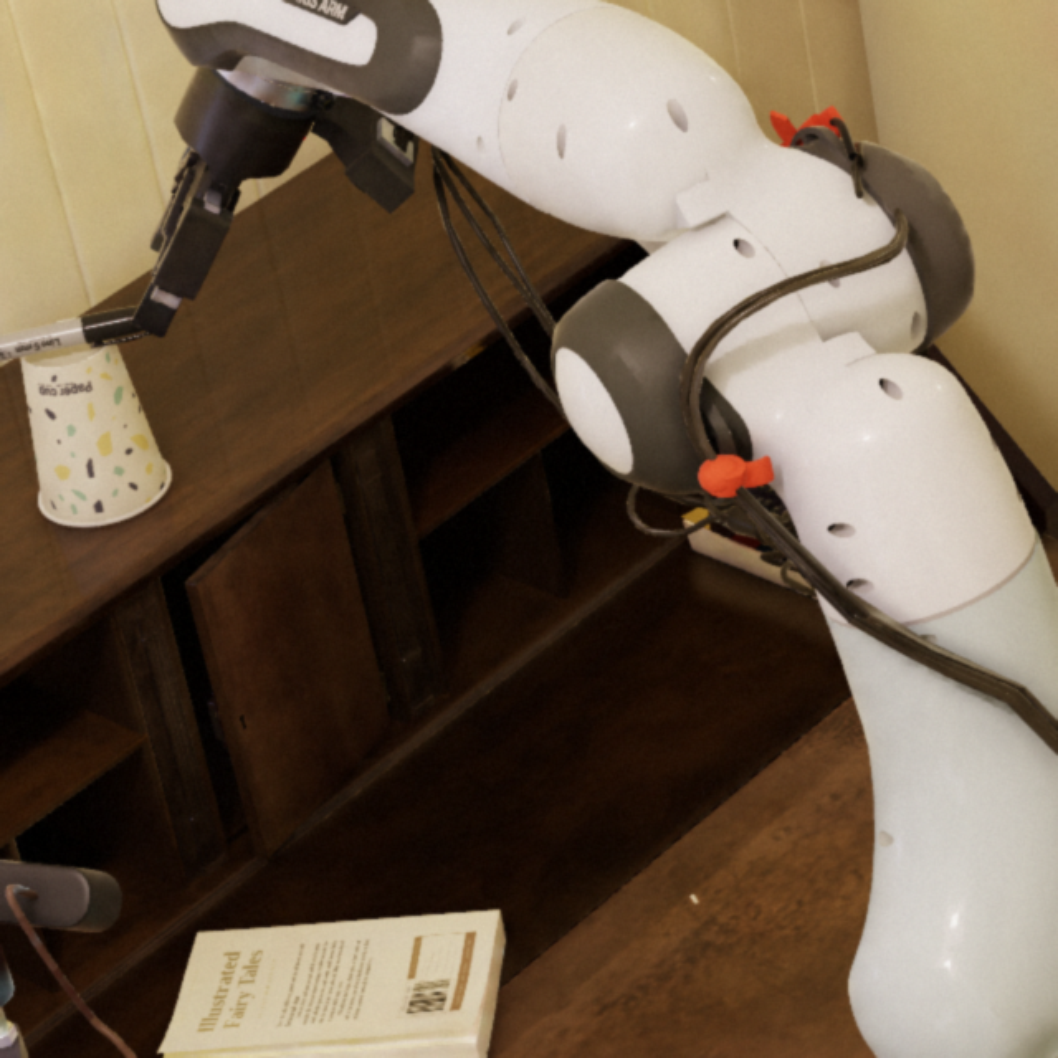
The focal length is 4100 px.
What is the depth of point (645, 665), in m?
2.813
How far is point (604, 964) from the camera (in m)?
2.566
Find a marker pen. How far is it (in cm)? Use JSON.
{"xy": [27, 343], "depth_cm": 255.7}
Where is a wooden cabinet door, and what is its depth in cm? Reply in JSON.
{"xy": [309, 624], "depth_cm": 268.9}
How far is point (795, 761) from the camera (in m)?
2.699
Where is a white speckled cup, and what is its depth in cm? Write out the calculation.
Location: (119, 467)
Opposite edges: (33, 442), (148, 428)
Size in the image = √((148 − 33)² + (442 − 428)²) = 116 px
True size ≈ 7.3 cm
Depth = focal length × true size ÷ size in the image = 4100 × 7.3 ÷ 116 = 258.0 cm
